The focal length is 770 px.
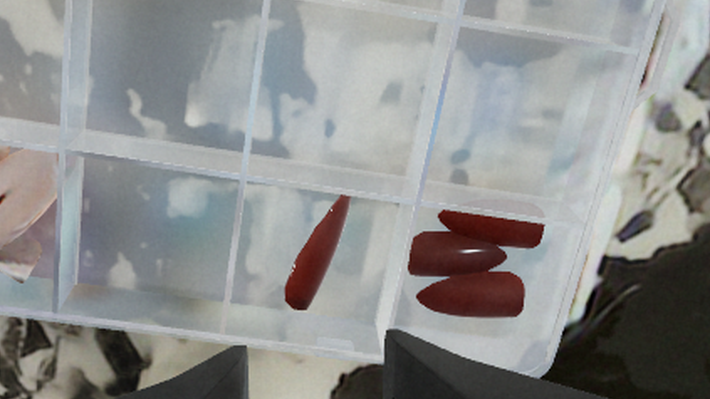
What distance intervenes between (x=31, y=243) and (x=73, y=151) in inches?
1.16

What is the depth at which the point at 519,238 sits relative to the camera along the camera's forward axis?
0.524ft

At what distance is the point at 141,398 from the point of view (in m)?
0.091

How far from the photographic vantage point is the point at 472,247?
0.161 m

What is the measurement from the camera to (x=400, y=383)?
0.385 ft

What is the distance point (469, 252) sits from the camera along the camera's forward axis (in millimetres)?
161

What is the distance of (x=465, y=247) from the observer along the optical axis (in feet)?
0.527

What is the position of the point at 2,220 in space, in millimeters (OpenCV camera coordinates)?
(-69, 4, 148)

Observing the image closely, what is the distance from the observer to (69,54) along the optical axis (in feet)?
0.431

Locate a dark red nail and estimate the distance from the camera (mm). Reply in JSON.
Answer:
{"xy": [450, 294], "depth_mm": 164}

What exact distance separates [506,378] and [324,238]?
6.8cm

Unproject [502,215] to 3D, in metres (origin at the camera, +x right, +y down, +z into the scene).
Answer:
(0.027, 0.003, 0.146)

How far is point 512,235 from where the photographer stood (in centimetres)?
15.9
